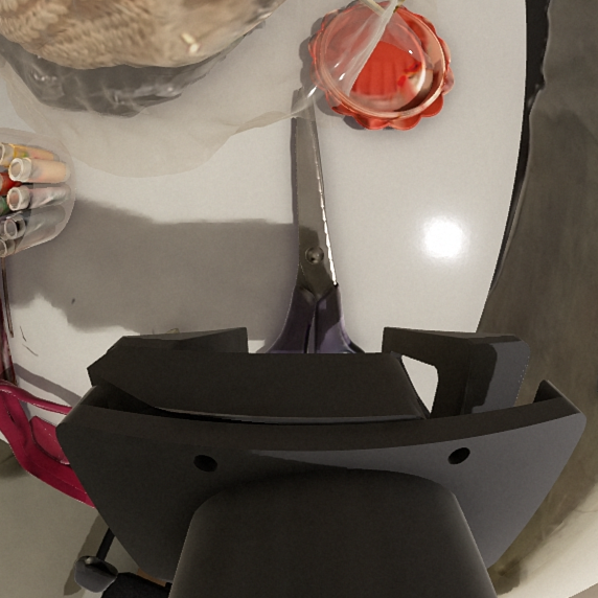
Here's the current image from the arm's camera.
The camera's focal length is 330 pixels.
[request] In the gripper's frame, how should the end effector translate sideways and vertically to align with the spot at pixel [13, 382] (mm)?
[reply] 278 millimetres to the left, 80 millimetres down
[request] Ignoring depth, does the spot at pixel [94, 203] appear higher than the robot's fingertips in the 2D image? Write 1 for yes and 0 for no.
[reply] 1
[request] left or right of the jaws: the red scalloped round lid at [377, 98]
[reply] right
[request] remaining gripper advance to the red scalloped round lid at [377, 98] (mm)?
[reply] ~46 millimetres
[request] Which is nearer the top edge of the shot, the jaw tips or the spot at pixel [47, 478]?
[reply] the jaw tips
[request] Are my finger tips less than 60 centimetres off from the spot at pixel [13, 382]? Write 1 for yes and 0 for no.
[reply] 1
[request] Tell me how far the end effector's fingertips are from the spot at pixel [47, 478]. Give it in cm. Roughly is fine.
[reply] ~33 centimetres
